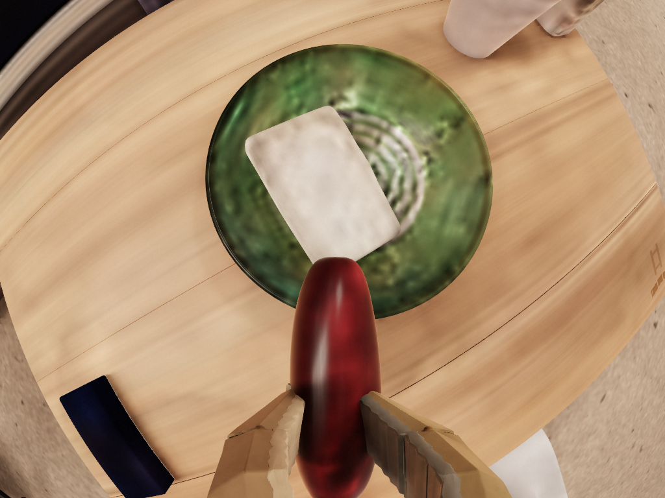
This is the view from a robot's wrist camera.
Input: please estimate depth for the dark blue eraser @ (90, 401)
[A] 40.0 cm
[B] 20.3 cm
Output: [B]
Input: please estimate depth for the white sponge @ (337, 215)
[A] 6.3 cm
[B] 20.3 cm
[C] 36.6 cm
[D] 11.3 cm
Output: [B]
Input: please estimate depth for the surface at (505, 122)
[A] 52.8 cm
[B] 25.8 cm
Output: [B]
